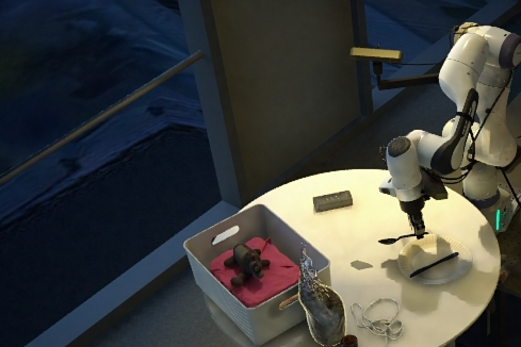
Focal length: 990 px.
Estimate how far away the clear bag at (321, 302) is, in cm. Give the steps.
Actual span: about 30.2 cm
Opposite edges: (301, 243), (336, 344)
Apparent span = sqrt((336 - 301)^2 + (344 - 243)^2) = 107 px
Distance = focal length * actual span / apparent span = 990 * 30.2 / 107 = 279.4 cm
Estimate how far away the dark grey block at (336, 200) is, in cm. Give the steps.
Actual span: about 13.1 cm
Opposite edges: (313, 205), (352, 197)
Apparent span = sqrt((352 - 313)^2 + (205 - 197)^2) = 40 px
Distance = focal length * actual span / apparent span = 990 * 13.1 / 40 = 324.2 cm
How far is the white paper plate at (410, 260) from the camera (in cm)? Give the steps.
Actual span: about 22.6 cm
Opposite edges: (397, 259), (472, 259)
Apparent span = 472 - 397 = 75 px
Distance = focal length * actual span / apparent span = 990 * 22.6 / 75 = 298.3 cm
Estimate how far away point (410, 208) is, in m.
2.875
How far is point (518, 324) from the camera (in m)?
3.999
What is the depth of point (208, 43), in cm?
429.3
